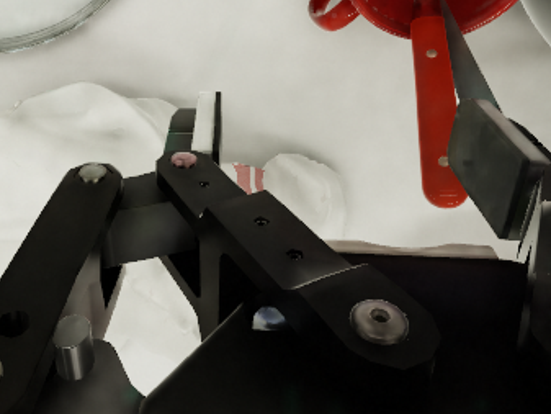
> In the actual world, point (434, 189) is how far from point (64, 64)?
24.2 cm.
> What is the distance between the camera and point (79, 225)?
9.8 cm.
> Point (198, 166) is how far from the camera?
11.7 cm.
> Depth-wise, which is further back, point (434, 189) or point (64, 64)?
Point (64, 64).
> Give the depth of point (492, 408) relative to the camera.
7.8 cm.
> Tell me if point (432, 15) is nearer to the camera than 50 cm. (Y/N)
Y.
> Find the distance between point (362, 270) and the camera.
8.4 cm.
